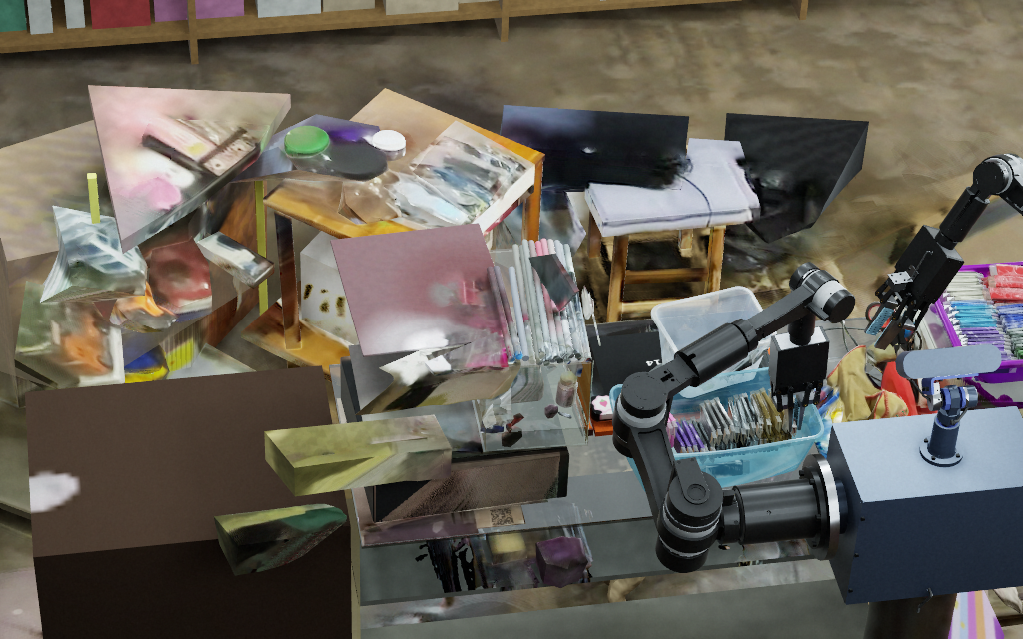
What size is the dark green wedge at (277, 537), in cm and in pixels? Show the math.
Actual size ≈ 19.8 cm
Edge pixels: (219, 546), (334, 530)
Size in the image = √((334 − 219)² + (546 − 530)²) = 116 px
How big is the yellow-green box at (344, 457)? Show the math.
Actual size ≈ 31.1 cm
Edge pixels: (268, 465), (450, 446)
Size in the image = √((450 − 268)² + (465 − 446)²) = 183 px
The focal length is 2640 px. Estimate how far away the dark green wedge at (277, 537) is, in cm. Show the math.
Depth = focal length × actual size / size in the image = 2640 × 19.8 / 116 = 450.6 cm
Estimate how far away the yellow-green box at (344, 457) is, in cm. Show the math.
Depth = focal length × actual size / size in the image = 2640 × 31.1 / 183 = 448.7 cm
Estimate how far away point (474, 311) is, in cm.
451.6
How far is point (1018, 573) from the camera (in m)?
4.175
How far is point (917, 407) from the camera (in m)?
4.693
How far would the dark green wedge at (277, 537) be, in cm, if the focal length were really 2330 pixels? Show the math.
Depth = focal length × actual size / size in the image = 2330 × 19.8 / 116 = 397.7 cm
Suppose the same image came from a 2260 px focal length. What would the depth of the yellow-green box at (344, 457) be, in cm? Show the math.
Depth = focal length × actual size / size in the image = 2260 × 31.1 / 183 = 384.1 cm
